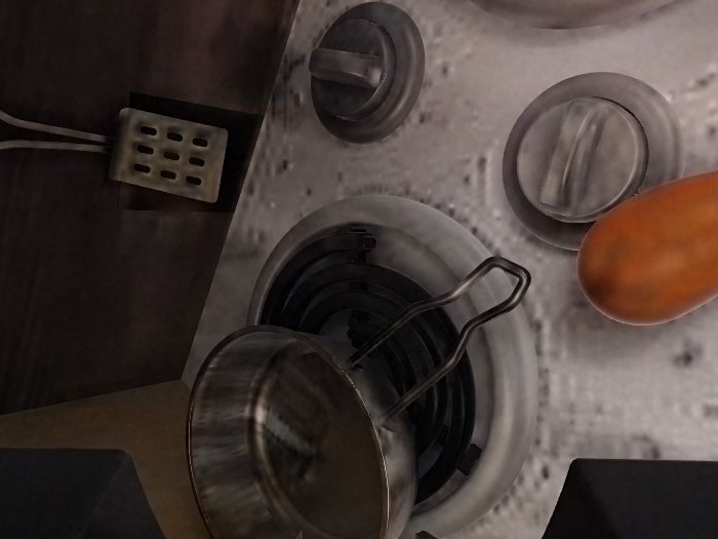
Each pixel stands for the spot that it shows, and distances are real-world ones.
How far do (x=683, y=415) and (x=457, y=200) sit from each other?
0.320 feet

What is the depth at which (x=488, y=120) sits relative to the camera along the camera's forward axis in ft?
0.673

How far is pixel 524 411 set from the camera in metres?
0.192

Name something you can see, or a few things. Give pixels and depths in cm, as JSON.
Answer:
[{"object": "silver metal pot", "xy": [257, 427], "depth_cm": 25.1}, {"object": "stove knob", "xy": [573, 155], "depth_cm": 16.7}, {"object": "slotted spatula", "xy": [126, 154], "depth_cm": 21.9}, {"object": "orange vegetable", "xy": [648, 272], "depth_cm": 14.5}]

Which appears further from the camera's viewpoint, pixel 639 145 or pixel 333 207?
pixel 333 207

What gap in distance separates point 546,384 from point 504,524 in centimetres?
5.3

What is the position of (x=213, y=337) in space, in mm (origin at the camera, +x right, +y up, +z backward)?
(-73, -34, -299)

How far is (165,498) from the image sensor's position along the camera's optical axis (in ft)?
0.786

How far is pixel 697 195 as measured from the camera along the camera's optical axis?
14.4 cm

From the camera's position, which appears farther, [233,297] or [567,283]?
[233,297]

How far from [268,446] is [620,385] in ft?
0.462

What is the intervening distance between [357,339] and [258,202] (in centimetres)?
9.2

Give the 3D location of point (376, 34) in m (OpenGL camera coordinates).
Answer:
(0.007, 0.086, -0.218)

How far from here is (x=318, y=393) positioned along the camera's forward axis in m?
0.230

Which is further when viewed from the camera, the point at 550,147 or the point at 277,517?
the point at 277,517

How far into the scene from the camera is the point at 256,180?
27.7 cm

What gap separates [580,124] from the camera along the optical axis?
0.166 metres

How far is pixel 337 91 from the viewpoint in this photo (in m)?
0.230
